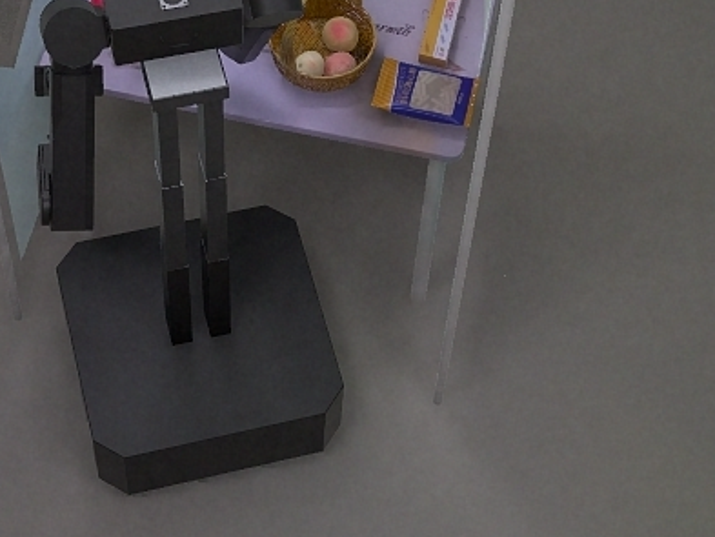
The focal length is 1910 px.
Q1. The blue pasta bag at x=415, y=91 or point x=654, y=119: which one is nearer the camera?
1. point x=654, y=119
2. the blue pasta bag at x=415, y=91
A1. 2

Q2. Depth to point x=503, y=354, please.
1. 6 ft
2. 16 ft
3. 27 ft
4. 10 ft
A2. 2

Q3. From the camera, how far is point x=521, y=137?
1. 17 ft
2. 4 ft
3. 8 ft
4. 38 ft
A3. 1

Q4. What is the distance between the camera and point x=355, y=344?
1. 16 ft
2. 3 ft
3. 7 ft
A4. 1

